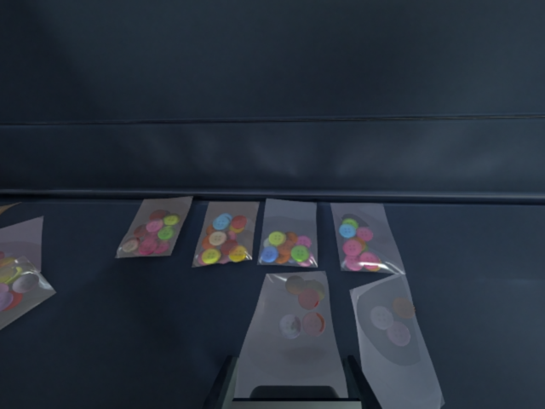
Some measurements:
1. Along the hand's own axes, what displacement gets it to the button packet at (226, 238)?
left 54 mm, then up 70 mm, then forward 65 mm
